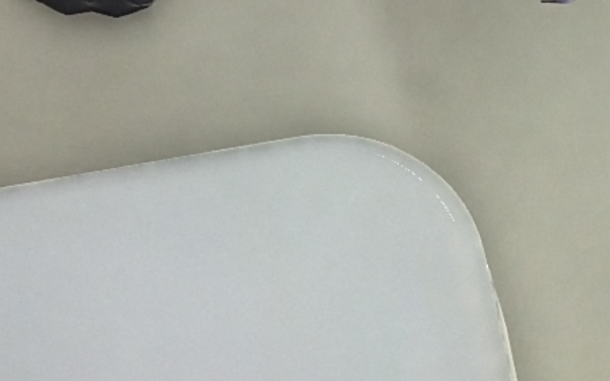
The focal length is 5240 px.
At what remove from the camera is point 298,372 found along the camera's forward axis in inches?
22.72

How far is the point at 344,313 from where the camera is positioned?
1.902 feet

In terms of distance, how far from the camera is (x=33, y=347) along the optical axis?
1.900ft

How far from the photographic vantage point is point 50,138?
62.1 cm

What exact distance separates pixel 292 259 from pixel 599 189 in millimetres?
50

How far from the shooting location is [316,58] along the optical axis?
2.048ft

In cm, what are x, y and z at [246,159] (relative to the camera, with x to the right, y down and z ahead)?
(-0.7, -0.4, 58.8)

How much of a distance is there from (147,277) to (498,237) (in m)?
0.052

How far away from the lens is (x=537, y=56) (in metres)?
0.624

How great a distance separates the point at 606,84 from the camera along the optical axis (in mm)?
622

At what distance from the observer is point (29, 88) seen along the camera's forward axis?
0.623 metres

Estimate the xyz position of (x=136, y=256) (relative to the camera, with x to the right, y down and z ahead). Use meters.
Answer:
(-0.019, 0.007, 0.583)

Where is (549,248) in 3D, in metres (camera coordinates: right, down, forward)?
(0.029, 0.007, 0.614)

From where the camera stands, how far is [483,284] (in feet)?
1.909

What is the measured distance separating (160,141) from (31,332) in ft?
0.156
